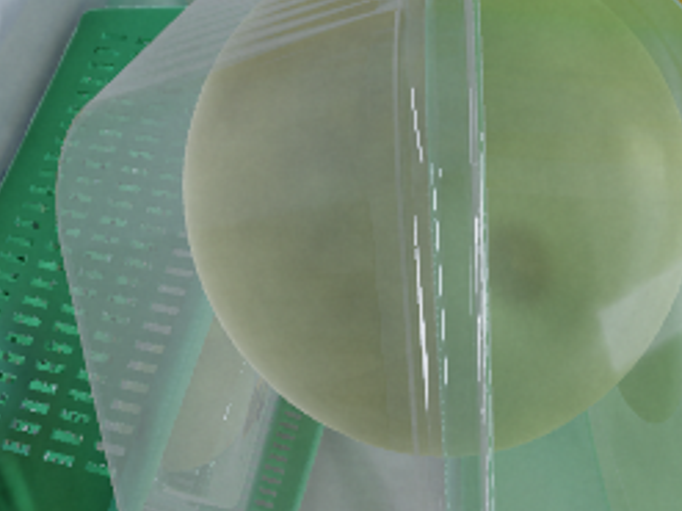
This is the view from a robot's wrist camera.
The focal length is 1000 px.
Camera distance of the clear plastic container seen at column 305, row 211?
9.3 cm
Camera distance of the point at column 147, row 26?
41.7 cm
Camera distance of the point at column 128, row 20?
42.2 cm
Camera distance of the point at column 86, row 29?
42.6 cm
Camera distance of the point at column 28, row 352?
37.2 cm
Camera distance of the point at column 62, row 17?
42.2 cm
